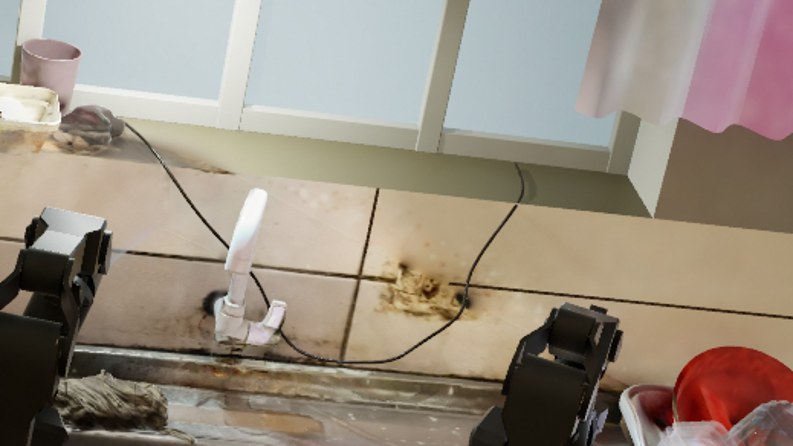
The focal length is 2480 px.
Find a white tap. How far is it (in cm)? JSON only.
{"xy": [228, 324], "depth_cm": 282.6}
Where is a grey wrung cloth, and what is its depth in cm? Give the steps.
Position in the image: (95, 405)
Edge pixels: (119, 428), (126, 380)
Apparent size = √((126 - 119)² + (428 - 380)²) = 49 px
Real size ≈ 5.7 cm
Depth = focal length × real size / apparent size = 2480 × 5.7 / 49 = 288.5 cm
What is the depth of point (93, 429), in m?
2.810
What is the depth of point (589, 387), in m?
2.328
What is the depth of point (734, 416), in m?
2.999
